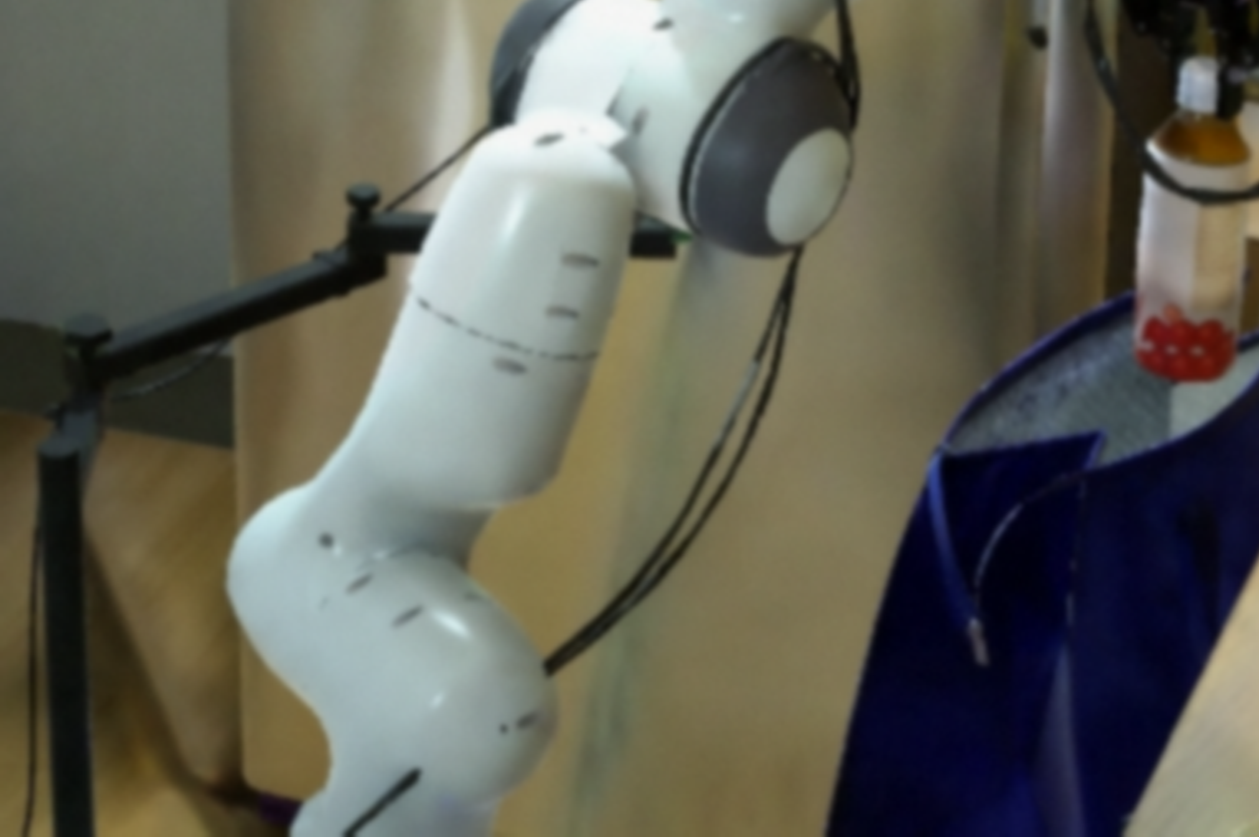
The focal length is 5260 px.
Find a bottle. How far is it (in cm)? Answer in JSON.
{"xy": [1184, 334], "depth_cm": 331.2}
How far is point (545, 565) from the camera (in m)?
4.502
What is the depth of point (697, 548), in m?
4.453
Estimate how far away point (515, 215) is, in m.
2.783
